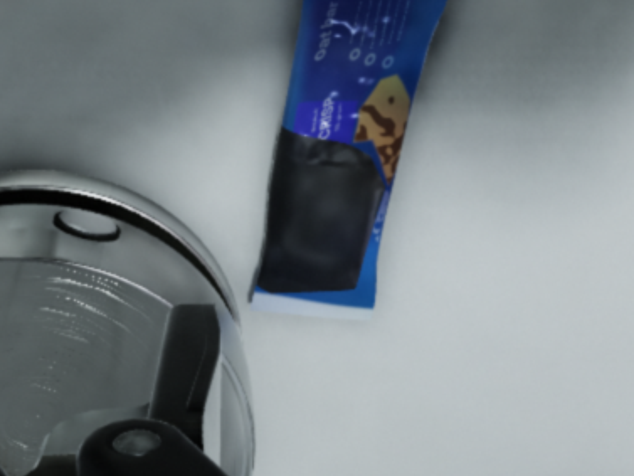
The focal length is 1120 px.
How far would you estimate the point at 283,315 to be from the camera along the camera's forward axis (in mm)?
442

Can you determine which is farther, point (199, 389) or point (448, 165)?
point (448, 165)

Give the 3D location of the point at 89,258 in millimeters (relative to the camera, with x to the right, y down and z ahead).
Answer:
(-73, 6, 355)

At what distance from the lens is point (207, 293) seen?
391mm

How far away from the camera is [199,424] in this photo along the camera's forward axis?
125mm

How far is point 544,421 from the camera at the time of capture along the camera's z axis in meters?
0.48

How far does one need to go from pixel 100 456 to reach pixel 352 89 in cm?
29.0

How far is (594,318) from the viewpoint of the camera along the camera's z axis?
460mm

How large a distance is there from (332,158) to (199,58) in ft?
0.20

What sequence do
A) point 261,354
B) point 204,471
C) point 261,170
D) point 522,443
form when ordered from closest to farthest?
point 204,471 < point 261,170 < point 261,354 < point 522,443

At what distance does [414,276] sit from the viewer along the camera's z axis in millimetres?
441

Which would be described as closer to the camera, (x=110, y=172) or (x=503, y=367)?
(x=110, y=172)

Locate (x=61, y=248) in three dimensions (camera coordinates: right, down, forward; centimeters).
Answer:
(-8.2, 0.3, 35.5)

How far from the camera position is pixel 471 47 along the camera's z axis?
40.3cm

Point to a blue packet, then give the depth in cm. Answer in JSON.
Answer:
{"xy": [345, 126], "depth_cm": 39.7}

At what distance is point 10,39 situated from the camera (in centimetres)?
38.2

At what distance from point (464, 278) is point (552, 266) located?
35 millimetres
